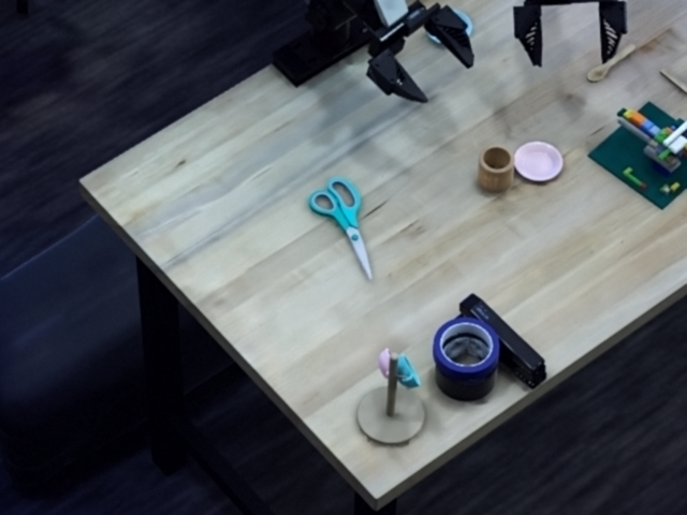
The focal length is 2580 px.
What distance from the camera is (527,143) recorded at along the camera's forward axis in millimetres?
4250

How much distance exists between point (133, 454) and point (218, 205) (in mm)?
870

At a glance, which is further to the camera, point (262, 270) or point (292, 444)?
point (292, 444)

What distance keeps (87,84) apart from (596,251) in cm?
162.2

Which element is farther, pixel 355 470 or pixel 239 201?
pixel 239 201

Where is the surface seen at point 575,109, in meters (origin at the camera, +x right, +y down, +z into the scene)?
(0.386, -0.245, 4.292)

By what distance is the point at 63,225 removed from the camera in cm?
518.5

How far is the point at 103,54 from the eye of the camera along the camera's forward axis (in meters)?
5.447

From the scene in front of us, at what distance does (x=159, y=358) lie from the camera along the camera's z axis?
14.831ft

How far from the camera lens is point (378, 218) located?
13.631 ft

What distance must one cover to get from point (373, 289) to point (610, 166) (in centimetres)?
46.0

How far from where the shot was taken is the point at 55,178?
5.254 metres

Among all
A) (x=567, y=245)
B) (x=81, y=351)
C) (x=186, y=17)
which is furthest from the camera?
(x=186, y=17)

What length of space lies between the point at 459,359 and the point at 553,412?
0.986 m

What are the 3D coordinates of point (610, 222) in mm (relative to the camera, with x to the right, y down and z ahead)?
(430, -56, 4159)

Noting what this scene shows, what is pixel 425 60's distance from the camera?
171.19 inches

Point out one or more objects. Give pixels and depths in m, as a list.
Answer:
- black stapler (511,347): 3.952 m
- blue tape roll (452,368): 3.903 m
- colourful toy brick model (652,163): 4.225 m
- brown wooden container (493,159): 4.196 m
- black cylinder (483,385): 3.929 m
- teal scissors (346,217): 4.143 m

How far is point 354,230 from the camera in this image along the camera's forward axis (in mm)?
4131
